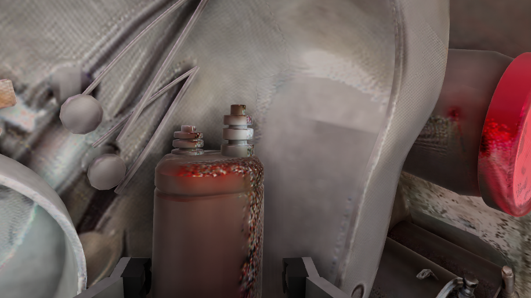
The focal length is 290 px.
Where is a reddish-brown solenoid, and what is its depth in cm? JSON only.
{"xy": [206, 195], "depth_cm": 13.6}
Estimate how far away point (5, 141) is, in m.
0.14
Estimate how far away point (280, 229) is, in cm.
17.6
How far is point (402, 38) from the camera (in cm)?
14.3
